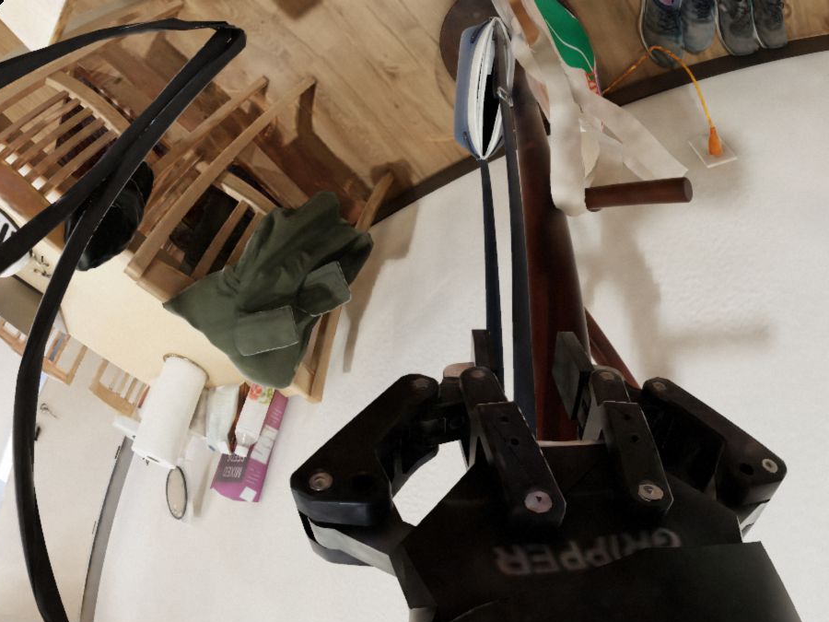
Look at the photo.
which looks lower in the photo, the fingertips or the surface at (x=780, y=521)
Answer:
The surface at (x=780, y=521).
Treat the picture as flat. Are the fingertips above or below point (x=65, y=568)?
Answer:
Above.
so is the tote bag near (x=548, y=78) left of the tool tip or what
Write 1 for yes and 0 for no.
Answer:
0
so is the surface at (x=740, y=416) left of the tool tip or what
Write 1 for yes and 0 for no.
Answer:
0
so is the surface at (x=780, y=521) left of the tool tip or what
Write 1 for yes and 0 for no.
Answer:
0
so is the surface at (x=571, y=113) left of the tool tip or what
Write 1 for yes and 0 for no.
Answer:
0
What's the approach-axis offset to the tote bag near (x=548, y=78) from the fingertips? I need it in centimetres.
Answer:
About 26.2 centimetres.
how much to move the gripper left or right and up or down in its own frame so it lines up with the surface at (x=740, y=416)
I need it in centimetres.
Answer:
32.1 centimetres to the right and 16.3 centimetres down.
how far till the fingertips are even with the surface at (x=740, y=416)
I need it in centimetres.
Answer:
About 15.1 centimetres.
